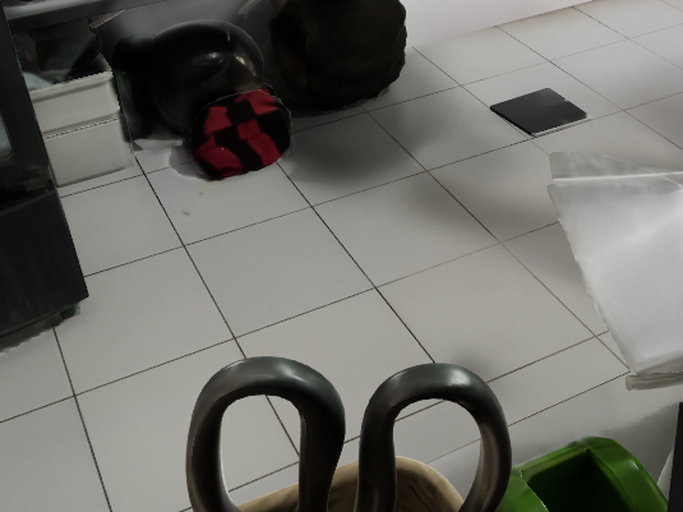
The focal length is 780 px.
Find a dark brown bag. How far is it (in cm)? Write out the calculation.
Position in the image: (358, 19)
Edge pixels: (266, 45), (407, 38)
Apparent size = sqrt((407 - 266)**2 + (45 - 38)**2) = 141 px
Real size ~ 37.1 cm
Depth = focal length * real size / apparent size = 780 * 37.1 / 141 = 205.2 cm
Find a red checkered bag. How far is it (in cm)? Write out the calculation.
Position in the image: (240, 146)
Edge pixels: (190, 146), (290, 121)
Apparent size = sqrt((290 - 190)**2 + (146 - 121)**2) = 103 px
Real size ~ 24.9 cm
Depth = focal length * real size / apparent size = 780 * 24.9 / 103 = 188.6 cm
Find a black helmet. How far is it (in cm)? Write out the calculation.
Position in the image: (198, 67)
Edge pixels: (159, 91), (247, 33)
Apparent size = sqrt((247 - 159)**2 + (91 - 33)**2) = 105 px
Real size ~ 26.9 cm
Depth = focal length * real size / apparent size = 780 * 26.9 / 105 = 199.8 cm
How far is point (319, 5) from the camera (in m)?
1.932
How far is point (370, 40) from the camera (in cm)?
197.9
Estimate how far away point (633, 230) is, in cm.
34.6
